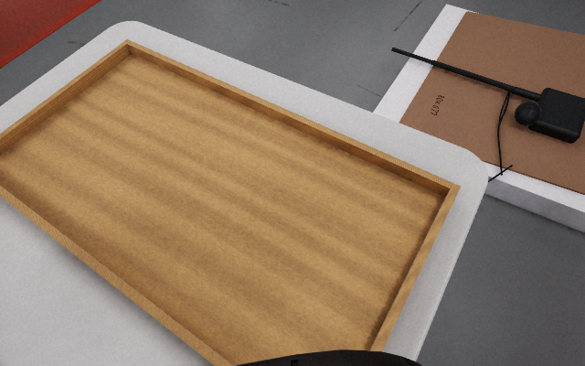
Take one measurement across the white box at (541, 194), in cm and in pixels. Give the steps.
Real size ≈ 11.1 cm
Edge pixels: (534, 213), (546, 182)
Apparent size = √((546 − 534)² + (213 − 182)²) = 33 px
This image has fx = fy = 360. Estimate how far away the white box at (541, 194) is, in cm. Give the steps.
Distance from the camera = focal length × real size ÷ apparent size = 360 × 11.1 ÷ 33 = 121.1 cm
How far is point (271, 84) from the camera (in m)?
0.49
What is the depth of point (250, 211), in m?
0.38
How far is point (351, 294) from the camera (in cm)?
32.8
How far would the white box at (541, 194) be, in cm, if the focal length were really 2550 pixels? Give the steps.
Distance from the camera = focal length × real size ÷ apparent size = 2550 × 11.1 ÷ 33 = 857.7 cm
